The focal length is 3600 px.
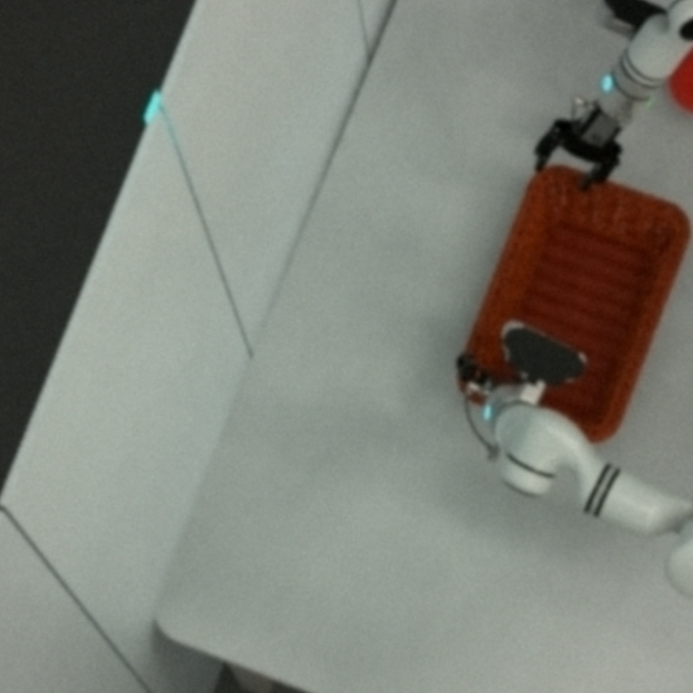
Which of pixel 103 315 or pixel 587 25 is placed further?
pixel 587 25

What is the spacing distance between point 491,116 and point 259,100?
2.096 ft

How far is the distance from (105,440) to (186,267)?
22.4 centimetres

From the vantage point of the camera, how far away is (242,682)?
16.242 feet

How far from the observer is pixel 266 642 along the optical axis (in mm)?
4285

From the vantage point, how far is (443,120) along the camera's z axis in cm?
442.3

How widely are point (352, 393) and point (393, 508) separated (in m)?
0.150

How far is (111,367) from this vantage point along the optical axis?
3.556 m

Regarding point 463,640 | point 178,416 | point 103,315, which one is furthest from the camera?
point 463,640

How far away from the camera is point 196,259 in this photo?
3799 millimetres

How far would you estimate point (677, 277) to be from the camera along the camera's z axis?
4.360 meters

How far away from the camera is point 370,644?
4277 mm

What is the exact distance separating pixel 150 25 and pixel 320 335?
1.038 metres

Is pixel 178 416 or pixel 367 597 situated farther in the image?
pixel 367 597

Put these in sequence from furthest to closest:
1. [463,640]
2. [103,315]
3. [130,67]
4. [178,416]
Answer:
1. [130,67]
2. [463,640]
3. [178,416]
4. [103,315]

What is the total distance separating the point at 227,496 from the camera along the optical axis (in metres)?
4.329

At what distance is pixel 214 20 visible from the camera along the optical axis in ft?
11.395

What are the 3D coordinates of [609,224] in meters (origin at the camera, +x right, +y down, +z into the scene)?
(0.318, -0.147, 4.361)

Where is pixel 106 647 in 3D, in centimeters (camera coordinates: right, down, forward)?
(-27.1, 34.0, 406.7)

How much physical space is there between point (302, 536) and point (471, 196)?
46.7 centimetres

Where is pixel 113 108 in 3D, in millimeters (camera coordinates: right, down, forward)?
(-339, -346, 5239)

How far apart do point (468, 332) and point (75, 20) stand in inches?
45.65
